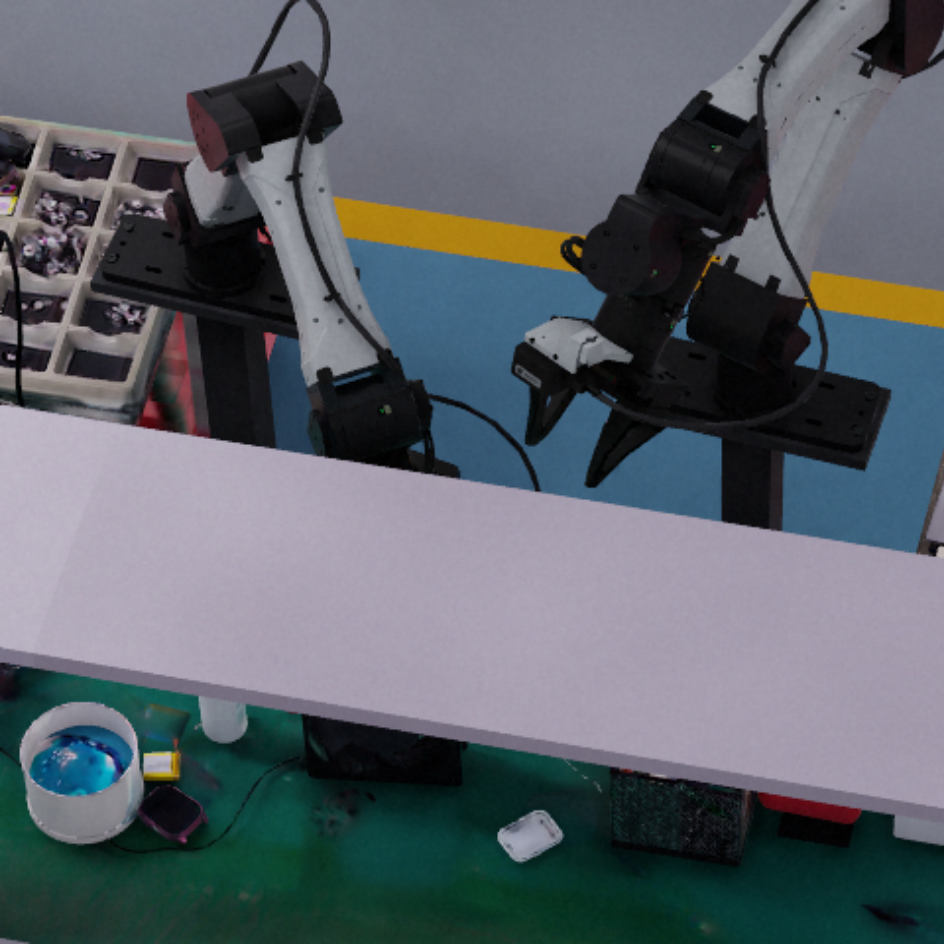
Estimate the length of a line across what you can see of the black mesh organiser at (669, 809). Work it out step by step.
Physical span: about 10.9 cm
Opposite edges: (609, 806), (748, 829)
Span in pixels = sqrt((748 - 609)^2 + (829 - 806)^2) = 141 px
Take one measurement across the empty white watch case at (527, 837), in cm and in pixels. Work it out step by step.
Physical span: about 4.4 cm
Opposite edges: (505, 849), (554, 823)
Span in pixels = sqrt((554 - 505)^2 + (849 - 823)^2) = 55 px
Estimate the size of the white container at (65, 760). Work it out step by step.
Physical span: about 10.8 cm
Opposite edges: (70, 703), (94, 843)
Span in pixels = sqrt((94 - 70)^2 + (843 - 703)^2) = 142 px
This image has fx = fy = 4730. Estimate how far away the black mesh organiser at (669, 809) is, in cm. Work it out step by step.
Distance = focal length * physical span / span in pixels = 4730 * 10.9 / 141 = 365.7 cm
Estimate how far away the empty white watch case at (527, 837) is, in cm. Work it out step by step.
Distance = focal length * physical span / span in pixels = 4730 * 4.4 / 55 = 378.4 cm
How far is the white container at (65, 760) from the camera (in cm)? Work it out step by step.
Distance = focal length * physical span / span in pixels = 4730 * 10.8 / 142 = 359.7 cm
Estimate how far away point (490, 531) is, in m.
3.247
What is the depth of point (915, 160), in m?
5.054
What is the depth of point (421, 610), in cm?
320.4
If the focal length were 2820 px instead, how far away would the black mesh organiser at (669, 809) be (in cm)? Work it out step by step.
Distance = focal length * physical span / span in pixels = 2820 * 10.9 / 141 = 218.0 cm
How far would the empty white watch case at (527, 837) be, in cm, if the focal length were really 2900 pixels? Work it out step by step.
Distance = focal length * physical span / span in pixels = 2900 * 4.4 / 55 = 232.0 cm
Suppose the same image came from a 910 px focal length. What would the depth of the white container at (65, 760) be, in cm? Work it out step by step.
Distance = focal length * physical span / span in pixels = 910 * 10.8 / 142 = 69.2 cm
